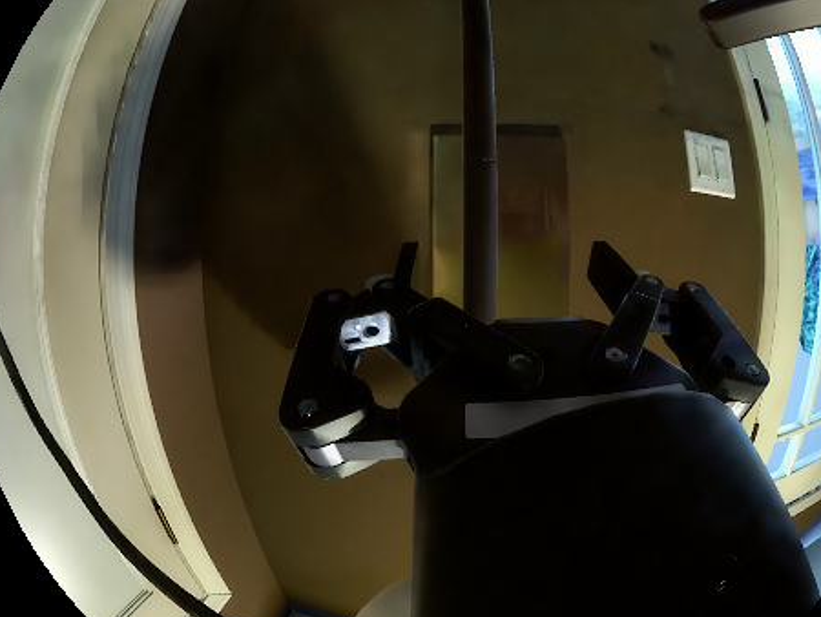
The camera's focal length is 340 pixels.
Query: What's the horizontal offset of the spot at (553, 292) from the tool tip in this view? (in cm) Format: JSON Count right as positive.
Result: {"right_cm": 13.3}
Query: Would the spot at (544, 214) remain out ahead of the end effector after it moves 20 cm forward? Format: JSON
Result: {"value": true}
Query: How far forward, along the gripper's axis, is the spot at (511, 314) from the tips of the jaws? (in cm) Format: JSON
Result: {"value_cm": 23.9}
